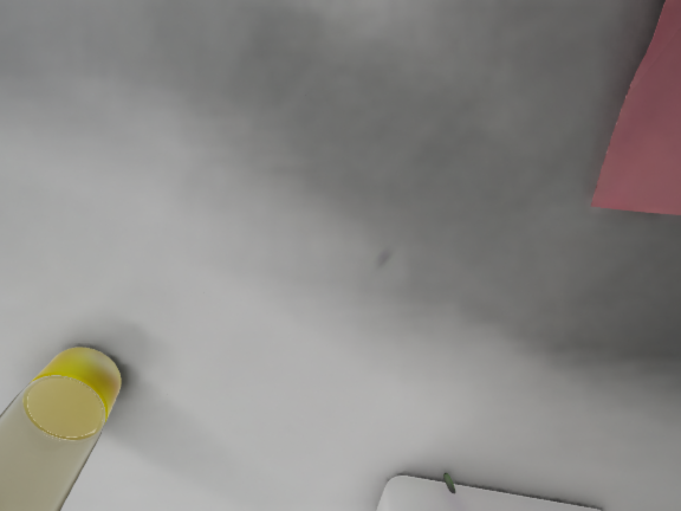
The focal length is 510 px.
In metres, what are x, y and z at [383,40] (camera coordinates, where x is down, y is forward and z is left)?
(-0.050, 0.120, -0.010)

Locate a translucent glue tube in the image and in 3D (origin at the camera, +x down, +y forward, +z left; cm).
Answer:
(56, 433), at (4.1, 11.4, 6.6)

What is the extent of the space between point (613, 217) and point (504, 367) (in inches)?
2.06

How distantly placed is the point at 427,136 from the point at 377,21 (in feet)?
0.10

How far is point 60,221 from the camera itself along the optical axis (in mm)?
131

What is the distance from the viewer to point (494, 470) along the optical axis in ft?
0.56

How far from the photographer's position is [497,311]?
149 mm

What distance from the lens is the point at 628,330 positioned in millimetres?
154

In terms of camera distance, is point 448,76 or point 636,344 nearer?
point 448,76

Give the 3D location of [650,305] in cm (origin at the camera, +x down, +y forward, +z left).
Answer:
(1.4, 15.1, -8.8)

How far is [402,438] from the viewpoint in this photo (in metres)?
0.17

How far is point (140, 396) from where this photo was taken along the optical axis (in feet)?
0.50

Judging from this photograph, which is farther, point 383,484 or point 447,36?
point 383,484

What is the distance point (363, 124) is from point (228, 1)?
4.2cm

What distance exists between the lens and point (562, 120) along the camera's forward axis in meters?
0.13

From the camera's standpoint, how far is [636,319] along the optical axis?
153 mm

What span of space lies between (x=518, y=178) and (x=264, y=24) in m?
0.07
